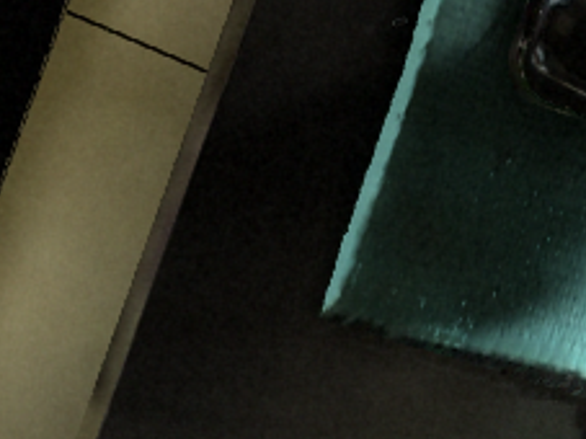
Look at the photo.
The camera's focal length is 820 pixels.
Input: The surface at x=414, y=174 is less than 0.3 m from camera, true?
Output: yes
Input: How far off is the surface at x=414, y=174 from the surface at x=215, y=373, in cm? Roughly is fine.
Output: 6 cm
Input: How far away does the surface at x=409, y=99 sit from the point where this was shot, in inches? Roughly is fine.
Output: 7 in
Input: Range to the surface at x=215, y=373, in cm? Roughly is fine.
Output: 17 cm
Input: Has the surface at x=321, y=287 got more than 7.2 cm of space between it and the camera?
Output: yes
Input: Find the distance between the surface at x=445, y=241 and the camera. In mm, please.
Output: 177 mm
